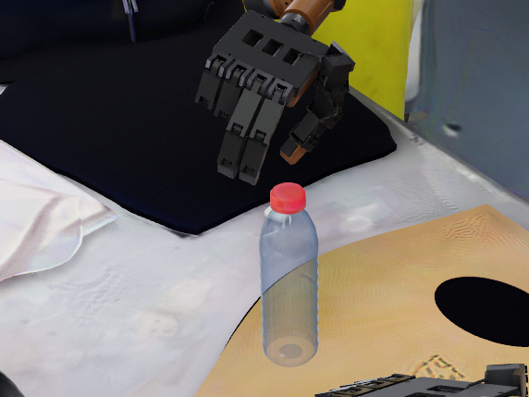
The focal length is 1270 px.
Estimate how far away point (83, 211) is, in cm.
174.2
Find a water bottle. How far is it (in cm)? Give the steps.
Position in the image: (295, 305)
Opposite edges: (260, 288), (317, 288)
Size in pixels = 317 - 260 = 57 px
True size ≈ 6.5 cm
Distance = focal length · true size / size in pixels = 1270 · 6.5 / 57 = 144.8 cm
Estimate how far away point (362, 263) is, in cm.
166.6
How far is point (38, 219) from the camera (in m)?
1.705
